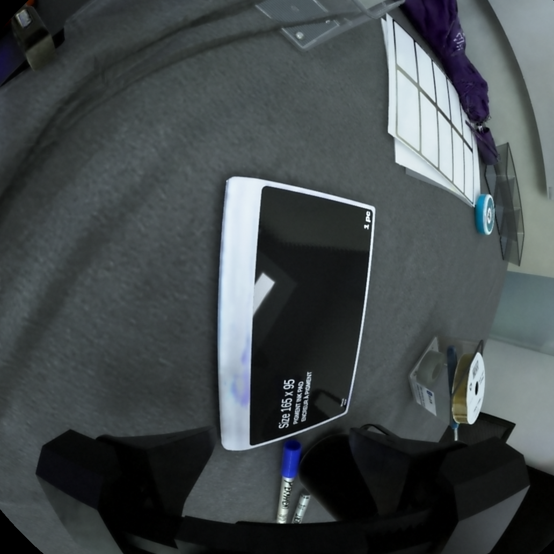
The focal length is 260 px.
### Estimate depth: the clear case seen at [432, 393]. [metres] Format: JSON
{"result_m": 0.261}

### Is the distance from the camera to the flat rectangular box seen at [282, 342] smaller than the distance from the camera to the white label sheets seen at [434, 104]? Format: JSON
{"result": true}

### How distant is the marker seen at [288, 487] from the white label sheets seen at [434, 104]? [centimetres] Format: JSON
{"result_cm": 50.2}

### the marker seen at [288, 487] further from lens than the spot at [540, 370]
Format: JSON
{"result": false}

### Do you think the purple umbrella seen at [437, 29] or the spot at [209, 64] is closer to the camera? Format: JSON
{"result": "spot at [209, 64]"}

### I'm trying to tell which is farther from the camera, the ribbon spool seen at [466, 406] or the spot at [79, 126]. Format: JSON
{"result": "ribbon spool seen at [466, 406]"}

